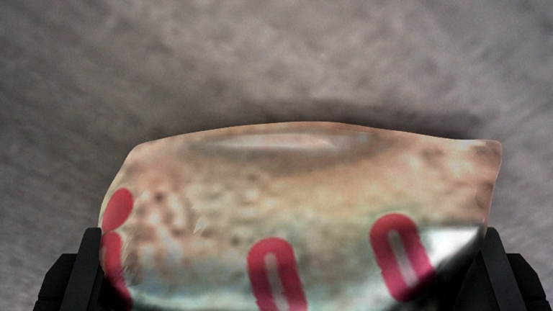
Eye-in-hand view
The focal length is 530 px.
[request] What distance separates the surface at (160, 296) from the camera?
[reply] roughly 4.1in
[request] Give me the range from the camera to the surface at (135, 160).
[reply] roughly 4.8in
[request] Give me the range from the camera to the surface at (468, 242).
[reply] roughly 4.0in
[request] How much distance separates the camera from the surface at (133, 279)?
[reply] roughly 4.1in
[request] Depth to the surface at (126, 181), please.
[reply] roughly 4.7in
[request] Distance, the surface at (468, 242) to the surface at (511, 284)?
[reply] roughly 0.5in
